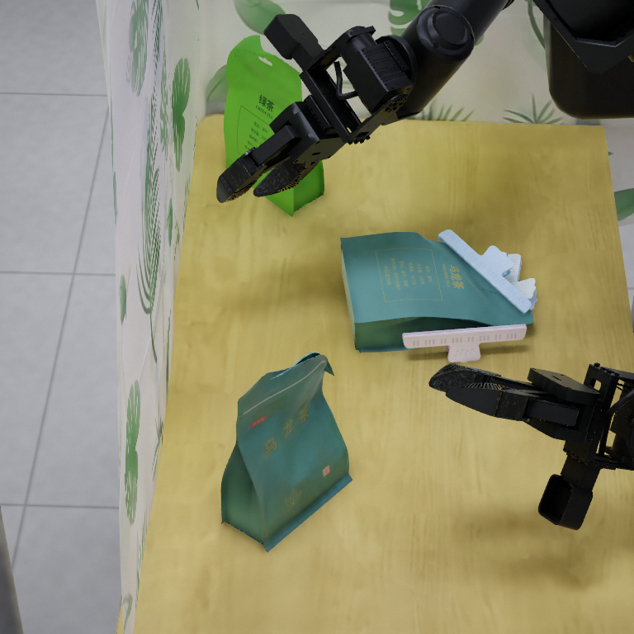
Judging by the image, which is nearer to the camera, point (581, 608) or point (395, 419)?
point (581, 608)

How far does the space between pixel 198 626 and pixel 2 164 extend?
1.988 meters

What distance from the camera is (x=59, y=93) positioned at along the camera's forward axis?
3865mm

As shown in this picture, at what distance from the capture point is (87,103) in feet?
12.591

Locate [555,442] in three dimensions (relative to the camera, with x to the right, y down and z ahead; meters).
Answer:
(0.284, 0.150, 2.076)

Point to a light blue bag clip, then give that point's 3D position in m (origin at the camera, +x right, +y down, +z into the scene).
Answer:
(492, 264), at (0.226, -0.068, 2.245)

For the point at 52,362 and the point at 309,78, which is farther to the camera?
the point at 52,362

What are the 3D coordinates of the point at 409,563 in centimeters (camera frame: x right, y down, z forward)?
(10.4, 27.5, 194.0)

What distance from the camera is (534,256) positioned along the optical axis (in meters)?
2.327

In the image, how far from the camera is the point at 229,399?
2.128 meters

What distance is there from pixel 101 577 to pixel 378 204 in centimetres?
86.1

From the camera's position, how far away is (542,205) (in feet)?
7.898

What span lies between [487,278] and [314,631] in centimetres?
57.4

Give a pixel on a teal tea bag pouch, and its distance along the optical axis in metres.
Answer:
[281, 438], 1.908 metres

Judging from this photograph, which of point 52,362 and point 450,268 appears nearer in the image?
point 450,268

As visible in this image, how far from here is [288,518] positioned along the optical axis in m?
1.966

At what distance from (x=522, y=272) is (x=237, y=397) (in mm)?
437

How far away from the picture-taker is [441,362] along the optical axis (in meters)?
2.177

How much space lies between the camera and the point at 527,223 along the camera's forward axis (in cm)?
237.8

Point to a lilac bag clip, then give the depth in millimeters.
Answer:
(460, 345), 2164 millimeters
